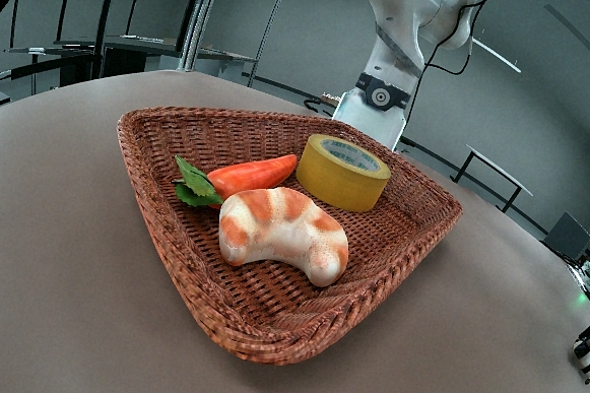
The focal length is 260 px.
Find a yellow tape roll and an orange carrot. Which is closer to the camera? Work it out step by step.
Yellow tape roll: pixel (355, 177), depth ≈ 26.8 cm
Orange carrot: pixel (203, 184), depth ≈ 17.8 cm
Compare the depths: 17.8 < 26.8
Closer to the camera: orange carrot
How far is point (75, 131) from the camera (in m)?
0.243
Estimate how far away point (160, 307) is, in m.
0.140
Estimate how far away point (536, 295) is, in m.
0.349
